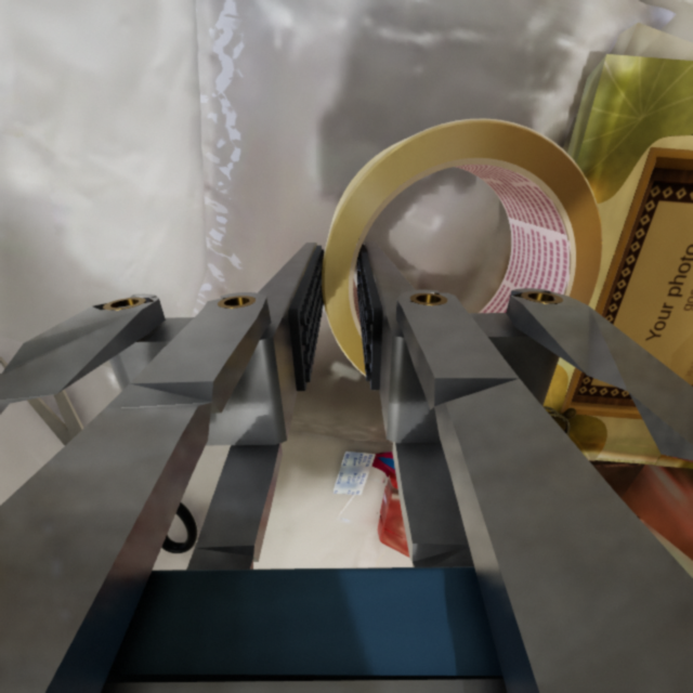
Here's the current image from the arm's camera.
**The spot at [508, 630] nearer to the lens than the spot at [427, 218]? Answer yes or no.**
Yes

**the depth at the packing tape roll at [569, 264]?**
110 mm

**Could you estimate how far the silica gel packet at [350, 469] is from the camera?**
264 mm

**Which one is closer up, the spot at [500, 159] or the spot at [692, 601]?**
The spot at [692, 601]

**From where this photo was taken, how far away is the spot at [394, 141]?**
165 mm

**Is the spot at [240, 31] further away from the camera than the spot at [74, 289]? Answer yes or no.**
No

